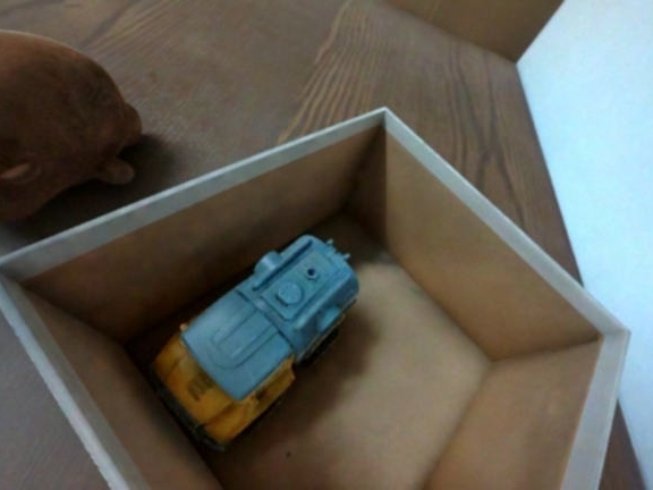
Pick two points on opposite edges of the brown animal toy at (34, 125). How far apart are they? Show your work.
True span ≈ 9.3 cm
Endpoints: (34, 34), (34, 212)
Span in pixels = 212 − 34 = 178 px
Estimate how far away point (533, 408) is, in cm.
15.7
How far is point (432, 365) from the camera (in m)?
0.214
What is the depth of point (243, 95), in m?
0.292
